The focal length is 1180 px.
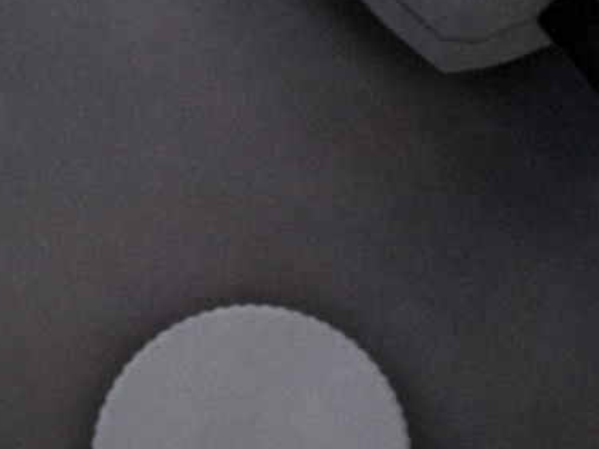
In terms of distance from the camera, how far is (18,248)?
0.191 metres

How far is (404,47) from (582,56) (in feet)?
0.122

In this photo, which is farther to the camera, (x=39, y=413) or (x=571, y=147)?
(x=571, y=147)

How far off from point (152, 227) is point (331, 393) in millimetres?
44

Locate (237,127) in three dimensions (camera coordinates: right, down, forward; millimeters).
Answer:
(-11, -17, 201)

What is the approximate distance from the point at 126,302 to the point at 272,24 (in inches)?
2.26

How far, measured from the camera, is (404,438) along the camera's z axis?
6.65 inches

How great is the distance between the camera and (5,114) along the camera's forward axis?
200mm

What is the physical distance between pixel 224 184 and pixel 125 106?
0.023 metres

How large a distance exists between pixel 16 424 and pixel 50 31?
0.232 ft

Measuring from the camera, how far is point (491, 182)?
0.654 feet

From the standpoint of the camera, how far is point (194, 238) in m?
0.193

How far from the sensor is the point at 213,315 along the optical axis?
0.175 meters

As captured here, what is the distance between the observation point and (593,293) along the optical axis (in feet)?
0.631

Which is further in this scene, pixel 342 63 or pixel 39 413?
pixel 342 63

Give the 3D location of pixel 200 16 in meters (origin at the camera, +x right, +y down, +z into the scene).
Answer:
(-0.018, -0.037, 0.210)

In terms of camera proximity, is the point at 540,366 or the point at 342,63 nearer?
the point at 540,366

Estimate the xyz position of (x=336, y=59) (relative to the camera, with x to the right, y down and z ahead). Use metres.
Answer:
(0.006, -0.029, 0.207)

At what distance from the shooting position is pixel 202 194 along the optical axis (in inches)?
7.72

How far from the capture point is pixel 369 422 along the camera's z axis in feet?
0.556

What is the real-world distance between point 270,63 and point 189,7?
0.019 metres
